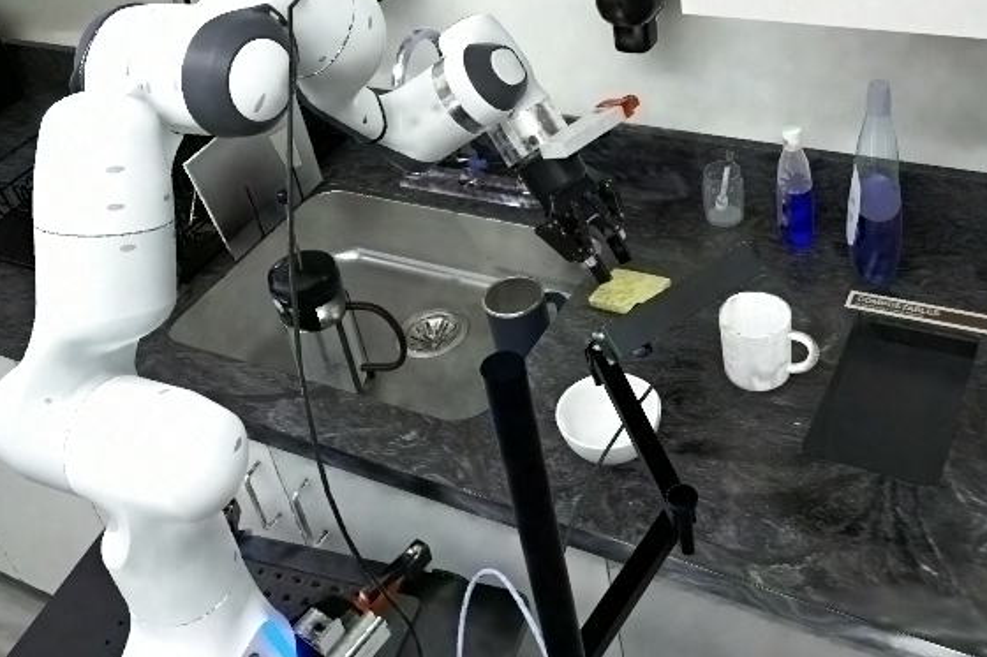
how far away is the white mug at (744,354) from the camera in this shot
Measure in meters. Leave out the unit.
1.29
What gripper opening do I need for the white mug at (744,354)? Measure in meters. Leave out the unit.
0.09
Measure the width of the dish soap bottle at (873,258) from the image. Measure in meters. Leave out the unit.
0.07
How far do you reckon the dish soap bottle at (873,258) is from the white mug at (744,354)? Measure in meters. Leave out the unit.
0.24
